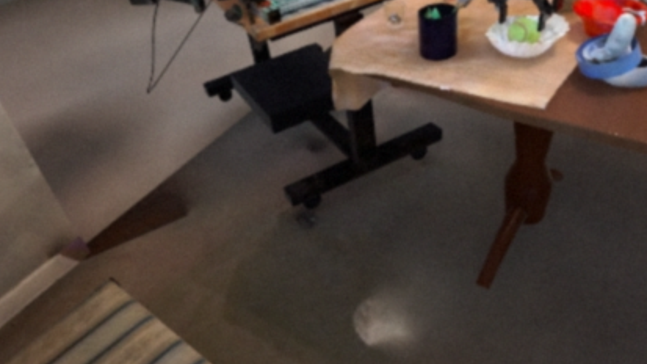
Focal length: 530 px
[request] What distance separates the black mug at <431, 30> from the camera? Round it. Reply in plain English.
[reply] 1.1 m.
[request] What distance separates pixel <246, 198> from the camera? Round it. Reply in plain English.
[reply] 2.1 m.
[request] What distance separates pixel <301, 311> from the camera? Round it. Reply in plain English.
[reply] 1.6 m.
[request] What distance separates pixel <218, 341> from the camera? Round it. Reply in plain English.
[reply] 1.6 m.
